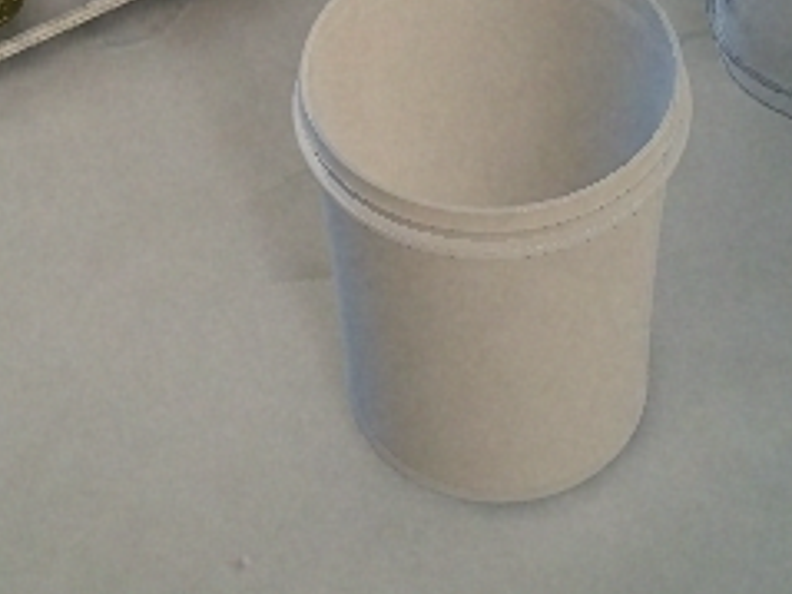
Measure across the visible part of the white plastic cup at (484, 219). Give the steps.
Physical size ≈ 9.1 cm
Edge pixels: (331, 250), (665, 184)
Apparent size = sqrt((665 - 331)^2 + (250 - 184)^2) = 340 px
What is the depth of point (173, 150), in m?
0.73
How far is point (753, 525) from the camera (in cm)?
60.7
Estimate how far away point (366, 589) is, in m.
0.61
